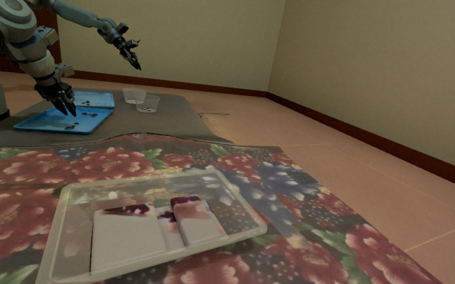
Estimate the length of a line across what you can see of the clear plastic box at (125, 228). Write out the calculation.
True size ≈ 29.1 cm
Endpoints: (48, 236), (258, 215)
Size in pixels = √((258 − 48)² + (236 − 215)²) = 211 px
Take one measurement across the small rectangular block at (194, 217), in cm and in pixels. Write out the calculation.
True size ≈ 5.7 cm
Endpoints: (178, 224), (207, 212)
Size in pixels = √((207 − 178)² + (224 − 212)²) = 31 px
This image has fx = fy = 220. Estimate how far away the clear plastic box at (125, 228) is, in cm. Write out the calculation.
Depth = focal length × true size ÷ size in pixels = 220 × 29.1 ÷ 211 = 30.3 cm
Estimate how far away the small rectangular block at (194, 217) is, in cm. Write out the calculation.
Depth = focal length × true size ÷ size in pixels = 220 × 5.7 ÷ 31 = 40.5 cm
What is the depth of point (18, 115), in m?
0.771
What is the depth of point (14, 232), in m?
0.335
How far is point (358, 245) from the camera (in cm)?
41.5
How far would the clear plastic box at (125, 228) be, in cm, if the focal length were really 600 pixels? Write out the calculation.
Depth = focal length × true size ÷ size in pixels = 600 × 29.1 ÷ 211 = 82.7 cm
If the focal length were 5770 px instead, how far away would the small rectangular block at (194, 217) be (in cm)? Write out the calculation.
Depth = focal length × true size ÷ size in pixels = 5770 × 5.7 ÷ 31 = 1060.9 cm
